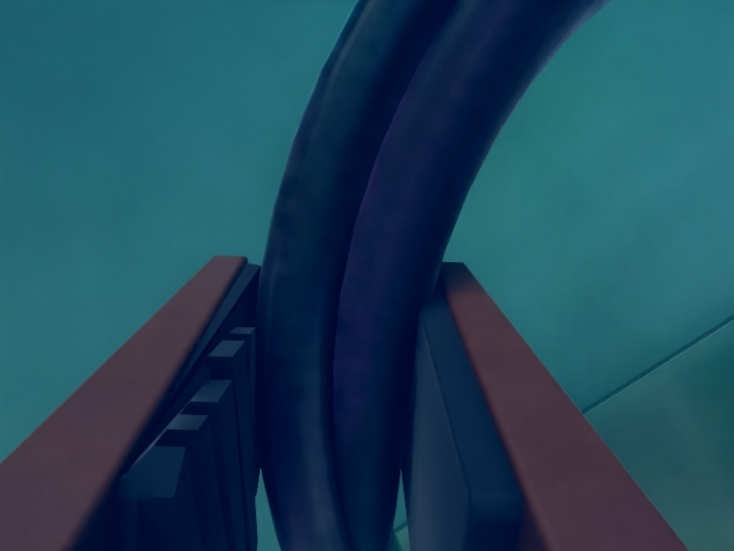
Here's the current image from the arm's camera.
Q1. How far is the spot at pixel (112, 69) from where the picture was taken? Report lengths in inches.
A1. 4.7 inches.

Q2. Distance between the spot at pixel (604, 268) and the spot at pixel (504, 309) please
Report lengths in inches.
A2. 1.2 inches.

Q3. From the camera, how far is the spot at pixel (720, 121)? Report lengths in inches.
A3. 5.3 inches.

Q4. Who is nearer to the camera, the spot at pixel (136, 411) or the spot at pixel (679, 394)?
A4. The spot at pixel (136, 411).

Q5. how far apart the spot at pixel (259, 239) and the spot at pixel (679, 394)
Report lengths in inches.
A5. 5.1 inches.

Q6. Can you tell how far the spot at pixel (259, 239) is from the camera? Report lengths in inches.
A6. 4.9 inches.

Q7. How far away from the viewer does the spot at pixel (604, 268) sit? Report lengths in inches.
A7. 5.3 inches.

